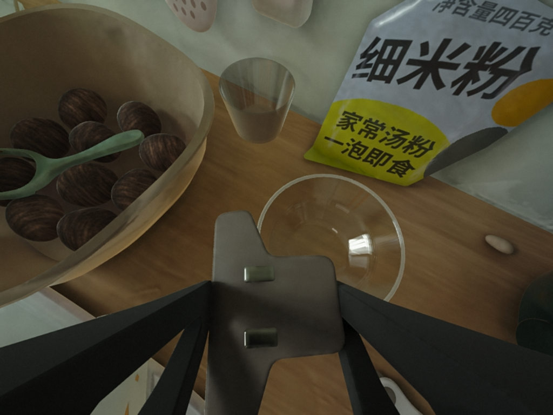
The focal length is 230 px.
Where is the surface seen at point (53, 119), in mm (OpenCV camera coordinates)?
(-258, -102, 265)

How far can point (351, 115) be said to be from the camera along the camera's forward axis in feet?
0.74

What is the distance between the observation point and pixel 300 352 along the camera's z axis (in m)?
0.08

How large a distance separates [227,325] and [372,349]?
0.19 m

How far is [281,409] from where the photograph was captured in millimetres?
192

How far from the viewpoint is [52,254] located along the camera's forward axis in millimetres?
218

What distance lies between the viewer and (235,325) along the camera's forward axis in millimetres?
86

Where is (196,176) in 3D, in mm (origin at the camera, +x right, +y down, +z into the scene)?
(-93, -36, 265)

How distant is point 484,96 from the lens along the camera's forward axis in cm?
16.7

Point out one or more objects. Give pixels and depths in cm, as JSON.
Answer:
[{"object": "dark brown ball", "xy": [42, 226], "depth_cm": 20.3}, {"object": "clear tumbler", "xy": [264, 108], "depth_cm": 30.0}, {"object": "green peeler", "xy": [44, 172], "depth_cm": 21.5}]

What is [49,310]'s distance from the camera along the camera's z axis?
0.19 m

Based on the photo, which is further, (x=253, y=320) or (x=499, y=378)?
(x=253, y=320)

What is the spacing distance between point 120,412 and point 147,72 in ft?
1.01

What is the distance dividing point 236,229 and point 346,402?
0.656 ft

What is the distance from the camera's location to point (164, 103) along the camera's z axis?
0.26m

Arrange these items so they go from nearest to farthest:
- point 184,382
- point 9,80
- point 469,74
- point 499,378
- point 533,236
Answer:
point 499,378, point 184,382, point 469,74, point 9,80, point 533,236

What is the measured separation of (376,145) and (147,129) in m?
0.24

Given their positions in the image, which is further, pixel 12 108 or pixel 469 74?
pixel 12 108
